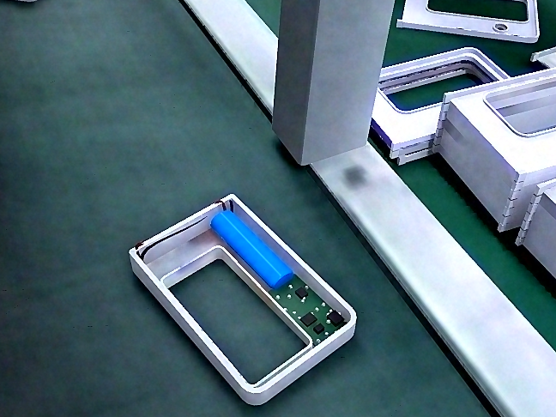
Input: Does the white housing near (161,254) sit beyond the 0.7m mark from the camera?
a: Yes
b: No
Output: b
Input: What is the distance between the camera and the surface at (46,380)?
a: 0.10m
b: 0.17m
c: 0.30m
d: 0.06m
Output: c
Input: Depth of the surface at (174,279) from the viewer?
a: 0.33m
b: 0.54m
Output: a
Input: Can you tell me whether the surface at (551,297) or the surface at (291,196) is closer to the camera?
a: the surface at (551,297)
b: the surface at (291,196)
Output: a
